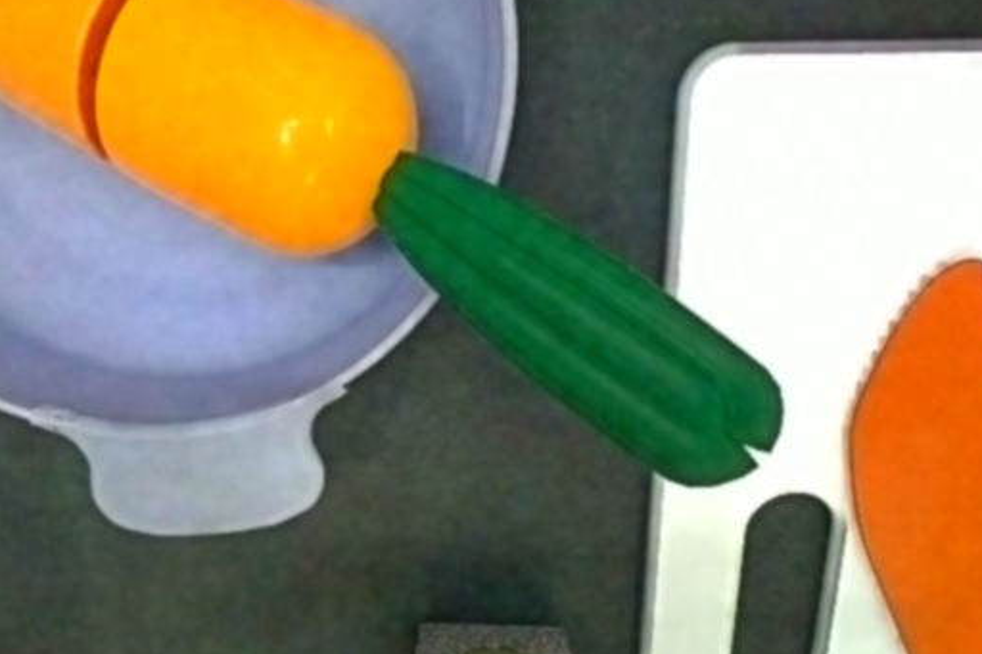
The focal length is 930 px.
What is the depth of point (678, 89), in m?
0.181
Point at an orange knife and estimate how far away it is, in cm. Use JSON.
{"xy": [971, 499], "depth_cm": 20.4}
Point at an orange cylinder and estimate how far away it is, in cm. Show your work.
Pixel: (29, 12)
Opposite edges: (308, 256), (408, 78)
Size in pixels = sqrt((408 - 308)^2 + (256 - 78)^2) = 204 px
Real size ≈ 3.0 cm
Depth = focal length * real size / size in pixels = 930 * 3.0 / 204 = 13.7 cm
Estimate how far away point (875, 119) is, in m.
0.180
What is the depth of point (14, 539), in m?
0.222
